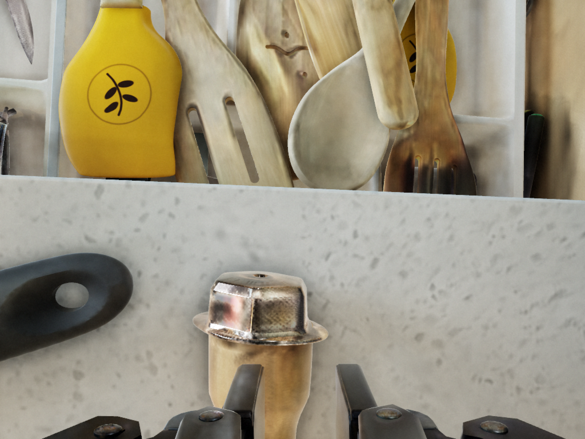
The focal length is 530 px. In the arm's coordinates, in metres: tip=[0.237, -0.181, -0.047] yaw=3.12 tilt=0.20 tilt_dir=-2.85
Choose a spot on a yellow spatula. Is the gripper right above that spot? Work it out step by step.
Yellow spatula: pixel (103, 100)
Going straight down, the gripper lands at: (287, 385)
Offset right in the image ≈ -0.077 m
Offset up in the image ≈ 0.118 m
Image right, in the arm's axes = (cos(yaw), sin(yaw)) = (cos(3.12), sin(3.12)) = (-1.000, 0.022)
Image up, in the arm's axes = (-sin(yaw), cos(yaw)) = (-0.022, -1.000)
Move = offset right * image right + offset up * image up = -0.077 * (-1.000, 0.022) + 0.118 * (-0.022, -1.000) = (0.074, -0.120) m
Target = tip + move = (0.237, -0.181) + (0.074, -0.120) = (0.311, -0.301) m
Length of the move = sqrt(0.074^2 + (-0.120)^2) = 0.141 m
Lined up (within 0.02 m)? 0.141 >= 0.02, so no
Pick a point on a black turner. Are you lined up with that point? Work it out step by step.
Black turner: pixel (29, 321)
Going straight down, the gripper lands at: (287, 385)
Offset right in the image ≈ -0.078 m
Offset up in the image ≈ 0.020 m
Image right, in the arm's axes = (cos(yaw), sin(yaw)) = (cos(3.12), sin(3.12)) = (-1.000, 0.022)
Image up, in the arm's axes = (-sin(yaw), cos(yaw)) = (-0.022, -1.000)
Move = offset right * image right + offset up * image up = -0.078 * (-1.000, 0.022) + 0.020 * (-0.022, -1.000) = (0.078, -0.022) m
Target = tip + move = (0.237, -0.181) + (0.078, -0.022) = (0.315, -0.203) m
Length of the move = sqrt(0.078^2 + (-0.022)^2) = 0.081 m
Lined up (within 0.02 m)? 0.081 >= 0.02, so no
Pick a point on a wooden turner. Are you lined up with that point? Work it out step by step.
Wooden turner: pixel (380, 44)
Going straight down, the gripper lands at: (287, 385)
Offset right in the image ≈ 0.074 m
Offset up in the image ≈ 0.155 m
Image right, in the arm's axes = (cos(yaw), sin(yaw)) = (cos(3.12), sin(3.12)) = (-1.000, 0.022)
Image up, in the arm's axes = (-sin(yaw), cos(yaw)) = (-0.022, -1.000)
Move = offset right * image right + offset up * image up = 0.074 * (-1.000, 0.022) + 0.155 * (-0.022, -1.000) = (-0.077, -0.153) m
Target = tip + move = (0.237, -0.181) + (-0.077, -0.153) = (0.160, -0.334) m
Length of the move = sqrt((-0.077)^2 + (-0.153)^2) = 0.171 m
Lined up (within 0.02 m)? 0.171 >= 0.02, so no
